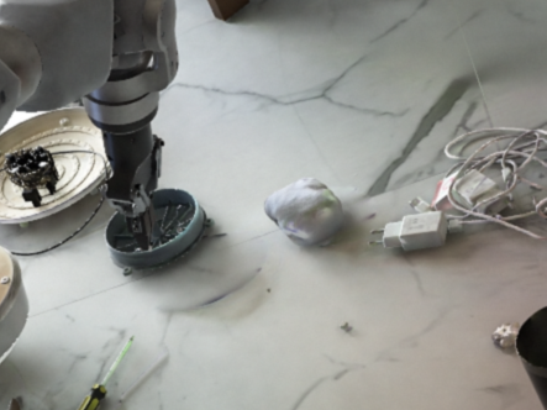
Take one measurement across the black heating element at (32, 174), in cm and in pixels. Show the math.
Actual size ≈ 5.0 cm
Endpoints: (15, 183), (55, 163)
Size in pixels = √((55 − 15)² + (183 − 163)²) = 45 px
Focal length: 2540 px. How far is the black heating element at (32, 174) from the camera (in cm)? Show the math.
Distance = focal length × actual size ÷ size in pixels = 2540 × 5.0 ÷ 45 = 282.2 cm
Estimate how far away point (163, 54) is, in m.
2.391
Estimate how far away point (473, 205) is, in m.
2.539
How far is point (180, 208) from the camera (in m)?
2.727
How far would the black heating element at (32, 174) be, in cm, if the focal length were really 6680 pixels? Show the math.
Distance = focal length × actual size ÷ size in pixels = 6680 × 5.0 ÷ 45 = 742.2 cm
